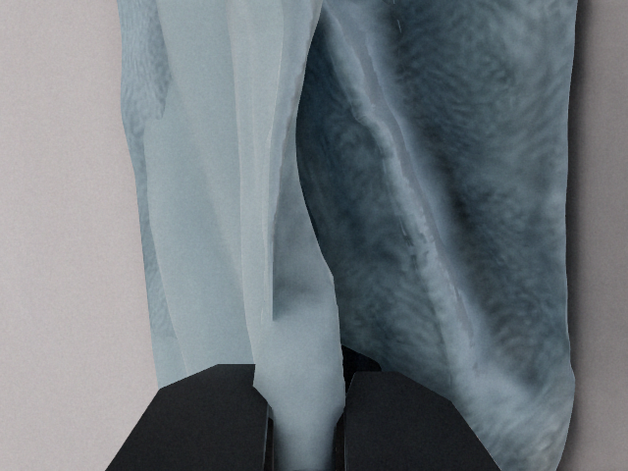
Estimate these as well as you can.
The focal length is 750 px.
Q1. Depth reading at the spot at 441,106?
A1. 9.8 cm

Q2. The spot at 87,204 or the spot at 300,161: which one is farther away from the camera?
A2. the spot at 87,204

Q3. Looking at this photo, what's the depth of the spot at 302,467?
A3. 6.8 cm

Q4. Is the spot at 162,401 at less than 17 cm from the camera?
A4. yep

Q5. Camera-to-spot at 500,301 range?
A5. 10.3 cm

Q6. Give me the range from the camera to the spot at 164,172.
A6. 16.2 cm

